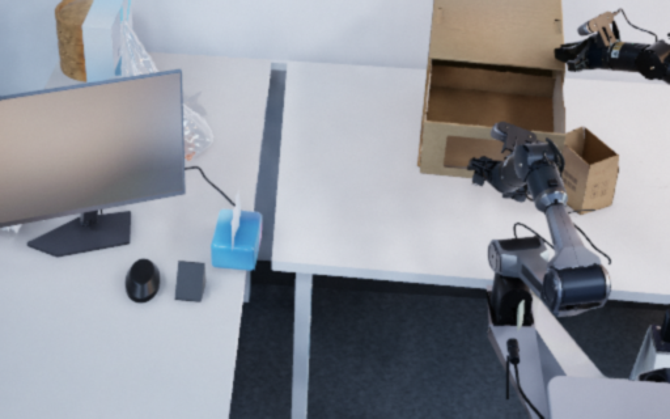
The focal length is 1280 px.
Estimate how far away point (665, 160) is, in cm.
283.6
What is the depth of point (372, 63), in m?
3.110
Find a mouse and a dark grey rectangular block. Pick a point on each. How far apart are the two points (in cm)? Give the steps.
Mouse: at (144, 275), depth ≈ 240.3 cm
Dark grey rectangular block: at (186, 280), depth ≈ 240.5 cm
Difference across the image ≈ 7.9 cm
Depth difference = 240.5 - 240.3 = 0.2 cm
Total distance = sqrt(difference across the image^2 + depth difference^2) = sqrt(7.9^2 + 0.2^2) = 7.9 cm
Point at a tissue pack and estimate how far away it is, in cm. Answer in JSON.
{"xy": [232, 228], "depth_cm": 241.8}
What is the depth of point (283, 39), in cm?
308.2
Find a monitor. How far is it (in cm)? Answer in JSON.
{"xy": [67, 134], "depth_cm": 232.1}
